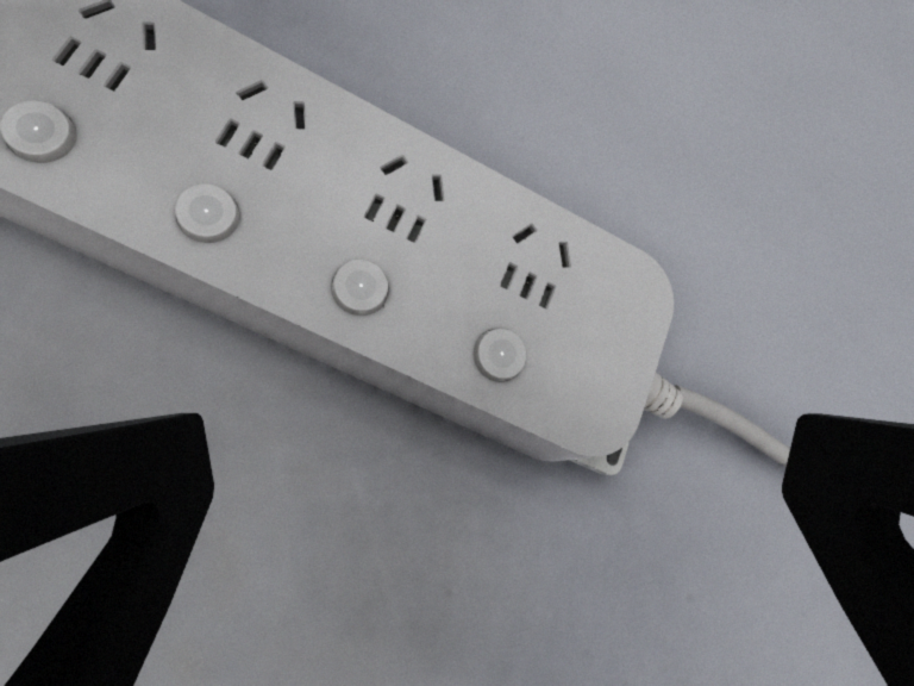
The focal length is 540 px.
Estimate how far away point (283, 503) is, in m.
0.156
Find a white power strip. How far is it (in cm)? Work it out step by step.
Position in the image: (539, 290)
Edges: (277, 341), (382, 109)
Size in the image = √((382 - 277)² + (341 - 109)²) = 255 px
True size ≈ 7.2 cm
Distance = focal length × true size / size in the image = 540 × 7.2 / 255 = 15.2 cm
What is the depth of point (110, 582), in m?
0.064
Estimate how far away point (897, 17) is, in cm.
26.2
